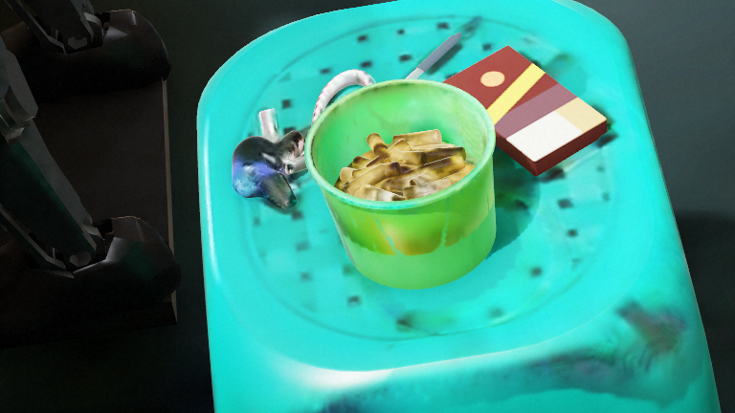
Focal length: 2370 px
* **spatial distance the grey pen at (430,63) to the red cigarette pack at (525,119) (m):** 0.09
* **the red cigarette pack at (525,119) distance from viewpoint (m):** 1.27
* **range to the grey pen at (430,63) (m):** 1.33
